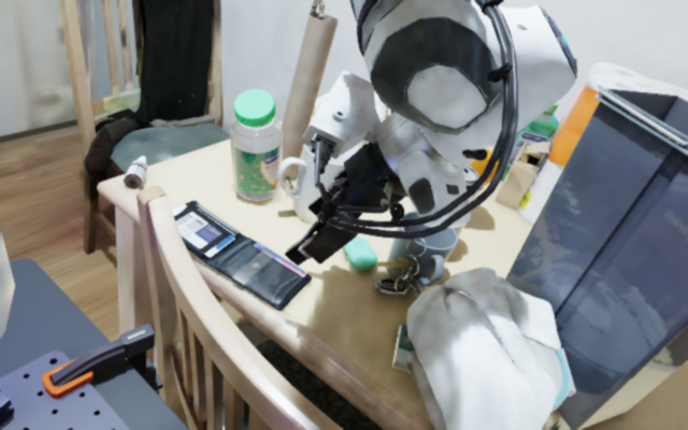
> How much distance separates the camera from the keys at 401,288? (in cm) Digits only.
70.4
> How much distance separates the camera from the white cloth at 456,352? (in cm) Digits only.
52.8
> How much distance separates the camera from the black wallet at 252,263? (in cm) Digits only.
67.2
